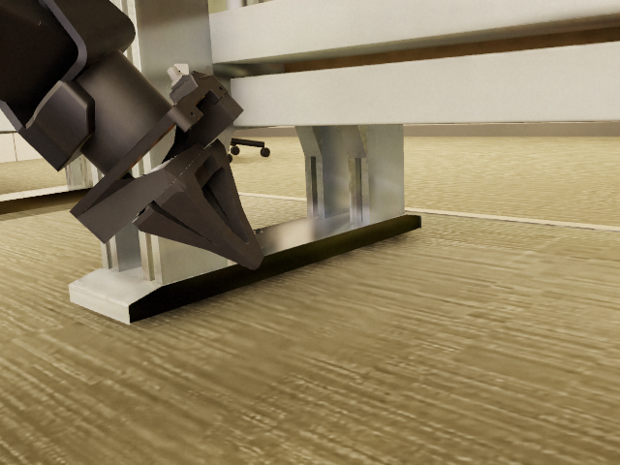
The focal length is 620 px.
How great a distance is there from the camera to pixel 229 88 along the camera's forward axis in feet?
3.307

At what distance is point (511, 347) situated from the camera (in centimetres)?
81.2

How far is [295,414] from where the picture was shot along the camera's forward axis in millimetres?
661

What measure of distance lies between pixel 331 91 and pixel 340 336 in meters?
0.346

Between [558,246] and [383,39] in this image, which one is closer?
[383,39]

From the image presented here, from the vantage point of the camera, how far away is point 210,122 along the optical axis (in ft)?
1.173

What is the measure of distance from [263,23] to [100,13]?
59.0cm

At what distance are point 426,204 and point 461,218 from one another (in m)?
0.236

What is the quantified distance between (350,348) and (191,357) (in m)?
0.213

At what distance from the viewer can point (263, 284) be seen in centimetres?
113.8

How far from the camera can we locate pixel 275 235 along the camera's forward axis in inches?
49.70

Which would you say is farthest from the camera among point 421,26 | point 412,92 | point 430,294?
point 430,294

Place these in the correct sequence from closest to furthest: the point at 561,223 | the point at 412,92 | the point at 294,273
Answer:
the point at 412,92 → the point at 294,273 → the point at 561,223

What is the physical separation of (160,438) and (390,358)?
1.016 ft

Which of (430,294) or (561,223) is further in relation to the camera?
(561,223)

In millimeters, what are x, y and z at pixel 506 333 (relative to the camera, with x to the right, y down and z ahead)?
(269, 139, 858)

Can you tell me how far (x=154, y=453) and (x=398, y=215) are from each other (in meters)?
0.925

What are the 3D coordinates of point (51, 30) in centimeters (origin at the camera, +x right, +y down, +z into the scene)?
(-13.0, -10.1, 30.5)

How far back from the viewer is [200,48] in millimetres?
955

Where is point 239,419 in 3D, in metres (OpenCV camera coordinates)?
(-0.075, 0.199, 0.653)

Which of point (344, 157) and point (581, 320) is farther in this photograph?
point (344, 157)

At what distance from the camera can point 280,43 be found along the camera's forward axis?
874 mm

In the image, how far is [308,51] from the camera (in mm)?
845
